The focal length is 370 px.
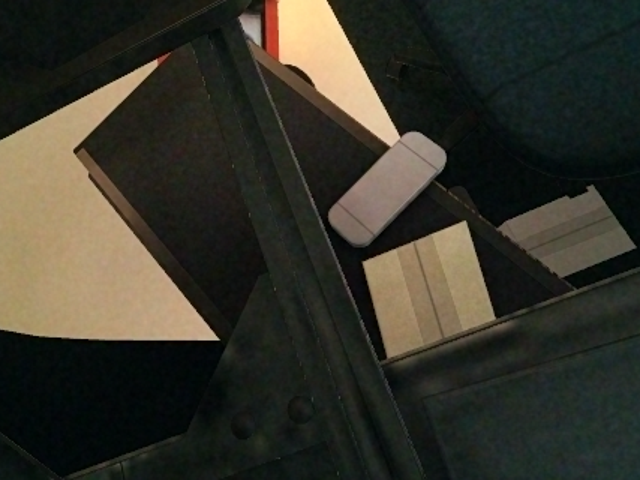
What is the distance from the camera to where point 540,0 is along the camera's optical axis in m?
0.424

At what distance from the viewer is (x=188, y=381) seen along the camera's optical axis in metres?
0.415

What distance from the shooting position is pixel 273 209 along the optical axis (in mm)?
121

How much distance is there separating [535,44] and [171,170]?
404 mm

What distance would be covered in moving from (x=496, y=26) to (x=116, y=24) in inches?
17.04

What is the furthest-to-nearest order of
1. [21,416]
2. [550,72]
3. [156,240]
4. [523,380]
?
[550,72], [156,240], [21,416], [523,380]

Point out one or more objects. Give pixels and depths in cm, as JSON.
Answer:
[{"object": "white rounded slab", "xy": [399, 176], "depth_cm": 28.7}]

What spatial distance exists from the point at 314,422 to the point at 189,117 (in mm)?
316

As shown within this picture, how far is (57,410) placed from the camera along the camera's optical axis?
24.1 centimetres

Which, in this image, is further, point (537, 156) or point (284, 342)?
point (537, 156)

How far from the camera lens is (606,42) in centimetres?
40.1

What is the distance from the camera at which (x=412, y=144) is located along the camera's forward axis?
291 millimetres

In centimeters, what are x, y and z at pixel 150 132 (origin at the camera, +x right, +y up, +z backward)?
(-16.6, 10.5, -35.1)

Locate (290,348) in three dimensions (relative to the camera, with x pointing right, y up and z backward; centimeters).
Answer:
(-1.0, -3.6, -12.1)

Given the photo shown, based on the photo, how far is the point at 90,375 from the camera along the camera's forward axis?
28.5 centimetres

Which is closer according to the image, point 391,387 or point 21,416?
point 391,387

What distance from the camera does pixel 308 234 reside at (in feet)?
0.365

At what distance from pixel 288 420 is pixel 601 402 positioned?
0.288ft
